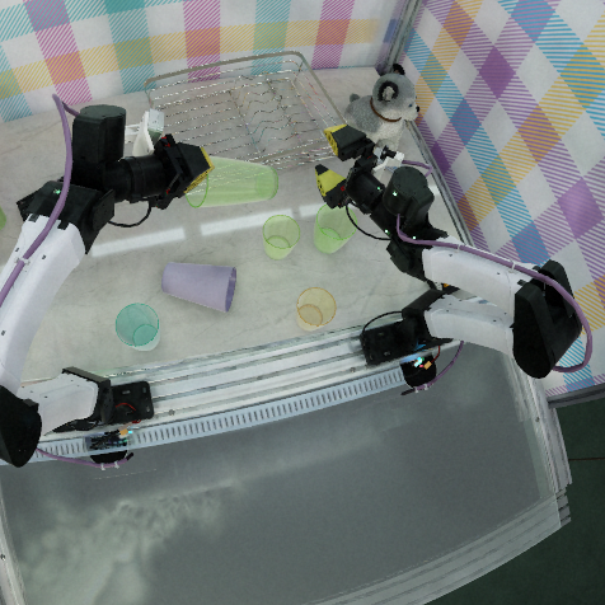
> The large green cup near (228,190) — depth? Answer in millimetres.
I'd say 622 mm.
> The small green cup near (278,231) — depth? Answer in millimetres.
I'd say 877 mm.
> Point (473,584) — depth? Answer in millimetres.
I'd say 1432 mm.
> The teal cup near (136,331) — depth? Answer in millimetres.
I'd say 779 mm.
